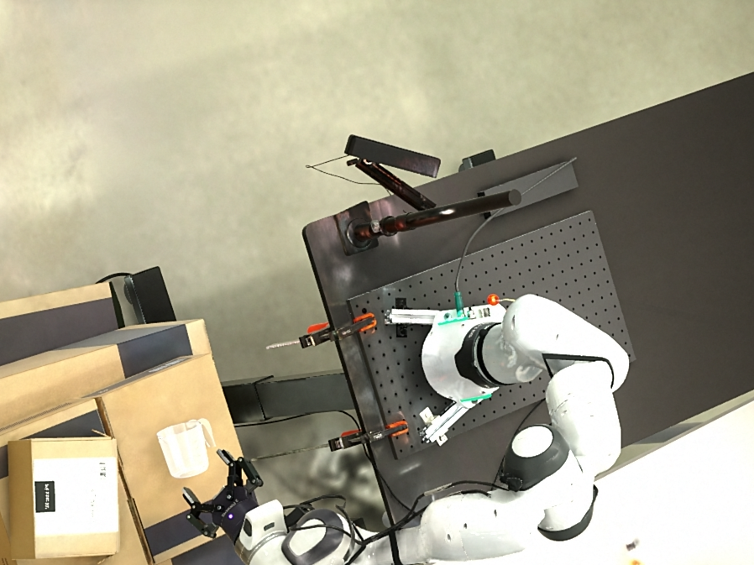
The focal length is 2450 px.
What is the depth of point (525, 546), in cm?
396.1
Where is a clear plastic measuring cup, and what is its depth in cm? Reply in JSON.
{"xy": [185, 442], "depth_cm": 428.7}
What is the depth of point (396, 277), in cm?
454.4
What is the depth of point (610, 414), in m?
4.052
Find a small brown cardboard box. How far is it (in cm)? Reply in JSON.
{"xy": [70, 505], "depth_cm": 413.5}
